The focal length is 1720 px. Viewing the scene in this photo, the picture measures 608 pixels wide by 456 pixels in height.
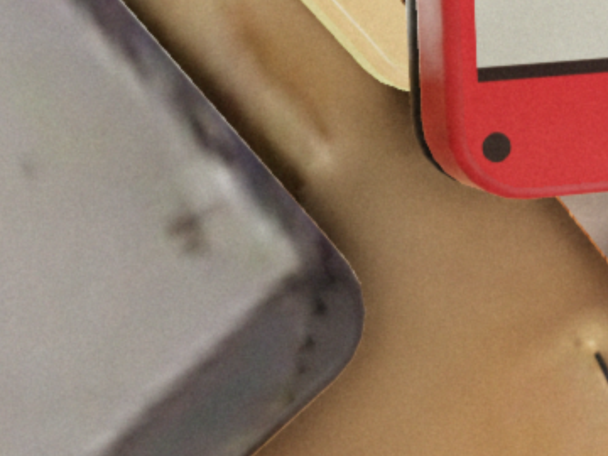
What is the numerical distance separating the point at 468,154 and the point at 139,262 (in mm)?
31

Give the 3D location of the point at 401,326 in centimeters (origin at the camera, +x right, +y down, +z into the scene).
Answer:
(1.0, 1.0, 17.5)

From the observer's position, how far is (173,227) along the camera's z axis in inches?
6.12

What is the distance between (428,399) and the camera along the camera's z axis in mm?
177

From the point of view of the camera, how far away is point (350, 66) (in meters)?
0.17

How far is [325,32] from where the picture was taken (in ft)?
0.55

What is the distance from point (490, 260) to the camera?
17.6cm

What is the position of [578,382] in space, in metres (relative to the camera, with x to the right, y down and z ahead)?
(0.028, 0.016, 0.181)

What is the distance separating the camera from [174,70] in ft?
0.50

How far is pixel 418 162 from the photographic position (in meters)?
0.17

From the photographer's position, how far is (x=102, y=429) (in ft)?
0.52

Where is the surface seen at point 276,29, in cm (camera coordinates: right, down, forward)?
(-0.3, -1.9, 16.6)

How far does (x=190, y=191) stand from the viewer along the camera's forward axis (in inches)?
6.11
